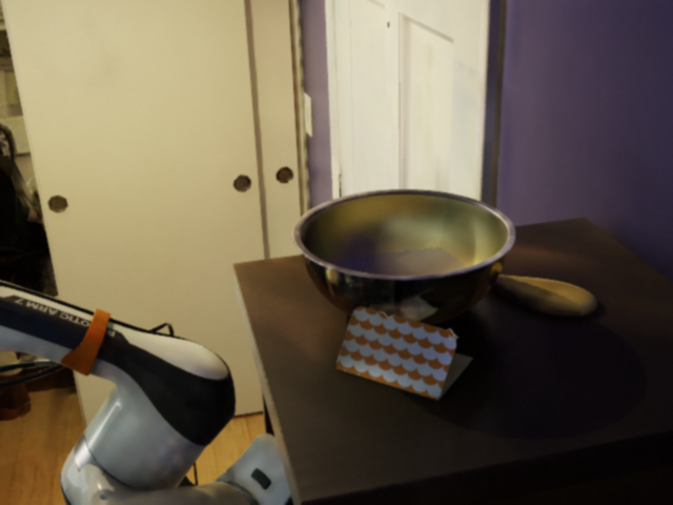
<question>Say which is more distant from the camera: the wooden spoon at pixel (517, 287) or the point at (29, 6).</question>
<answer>The point at (29, 6) is deeper.</answer>
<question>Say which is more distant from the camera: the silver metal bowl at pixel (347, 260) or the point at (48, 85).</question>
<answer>The point at (48, 85) is deeper.</answer>
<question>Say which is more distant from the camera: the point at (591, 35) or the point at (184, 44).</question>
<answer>The point at (184, 44) is deeper.</answer>
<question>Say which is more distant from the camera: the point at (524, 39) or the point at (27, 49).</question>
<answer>The point at (27, 49) is deeper.</answer>
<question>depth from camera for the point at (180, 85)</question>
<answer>It's roughly 8.3 ft from the lens.</answer>
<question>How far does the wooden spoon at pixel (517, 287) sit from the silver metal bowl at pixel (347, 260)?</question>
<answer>roughly 0.5 ft</answer>
